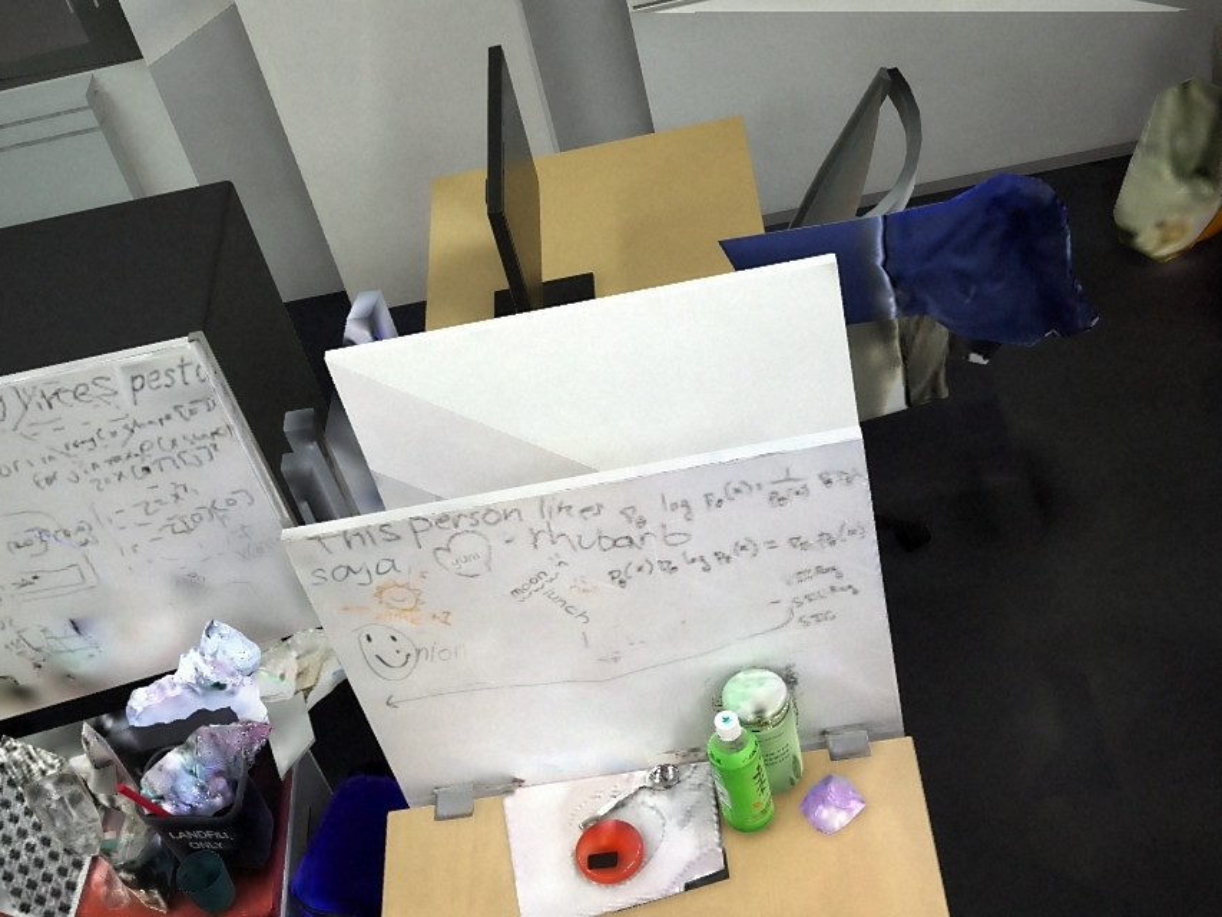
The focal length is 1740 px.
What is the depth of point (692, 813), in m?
2.325
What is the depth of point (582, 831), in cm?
234.6
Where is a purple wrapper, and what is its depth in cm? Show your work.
Position in the image: (824, 810)
Endpoints: (809, 822), (853, 785)
Size in pixels = √((853 − 809)² + (822 − 785)²) = 57 px
True size ≈ 7.8 cm
Distance = focal length × true size / size in pixels = 1740 × 7.8 / 57 = 238.1 cm
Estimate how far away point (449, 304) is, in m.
3.263
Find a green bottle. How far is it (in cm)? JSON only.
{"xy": [751, 783], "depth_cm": 220.8}
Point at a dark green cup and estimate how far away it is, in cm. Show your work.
Position in the image: (212, 887)
Endpoints: (190, 854), (219, 912)
Size in pixels = √((219 − 190)² + (912 − 854)²) = 65 px
True size ≈ 9.7 cm
Distance = focal length × true size / size in pixels = 1740 × 9.7 / 65 = 259.7 cm
